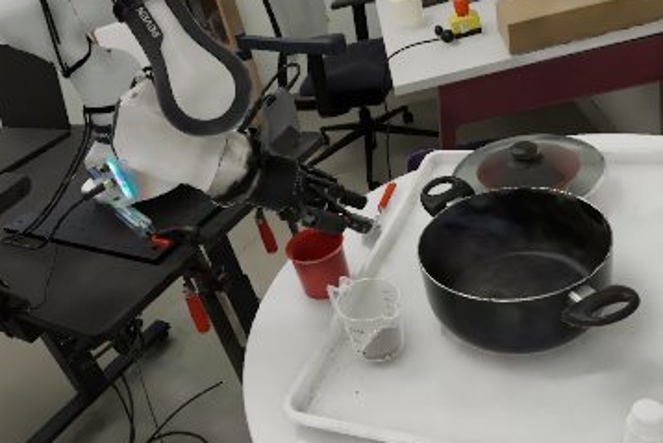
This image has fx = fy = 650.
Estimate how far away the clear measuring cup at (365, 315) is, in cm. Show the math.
Real size ≈ 10.6 cm
Edges: (362, 280), (370, 361)
Size in pixels = √((370 - 362)² + (361 - 280)²) = 81 px
Distance = focal length · real size / size in pixels = 650 · 10.6 / 81 = 85.1 cm
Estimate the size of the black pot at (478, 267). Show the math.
Real size ≈ 24.9 cm
Edges: (418, 261), (612, 274)
Size in pixels = √((612 - 418)² + (274 - 261)²) = 194 px
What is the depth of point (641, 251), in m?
0.912
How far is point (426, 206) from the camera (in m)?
0.953
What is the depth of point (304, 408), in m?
0.813
